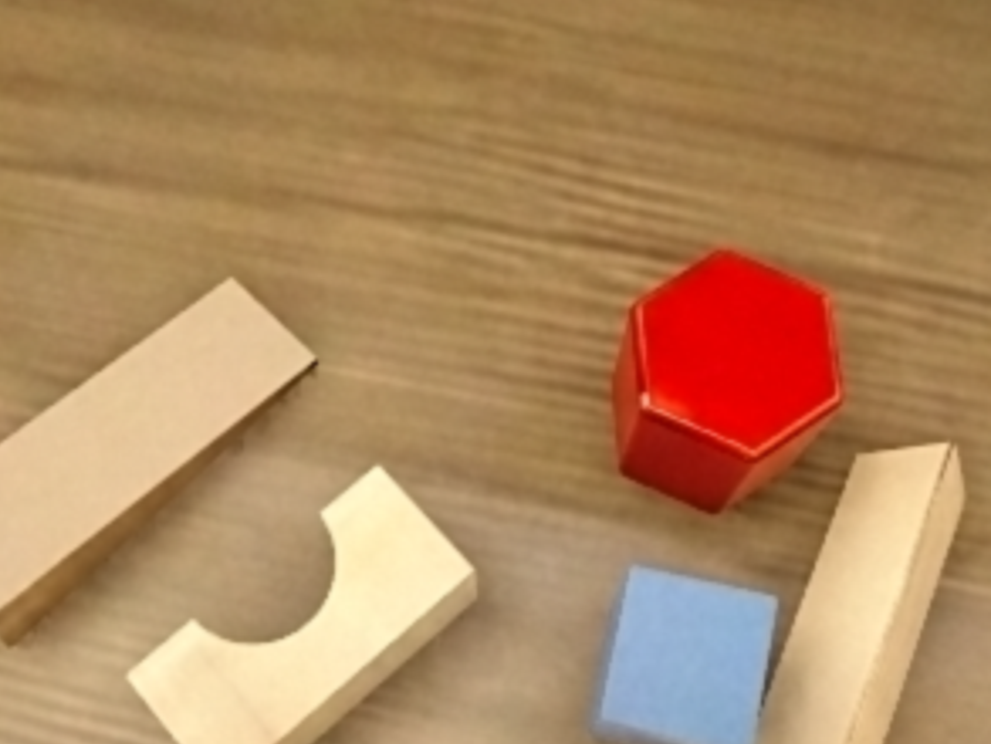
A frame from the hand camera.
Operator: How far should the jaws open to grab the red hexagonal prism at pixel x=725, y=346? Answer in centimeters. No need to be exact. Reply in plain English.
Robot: Around 4 centimetres across.
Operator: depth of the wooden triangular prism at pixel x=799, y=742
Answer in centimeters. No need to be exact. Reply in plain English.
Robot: Roughly 21 centimetres from the viewpoint.
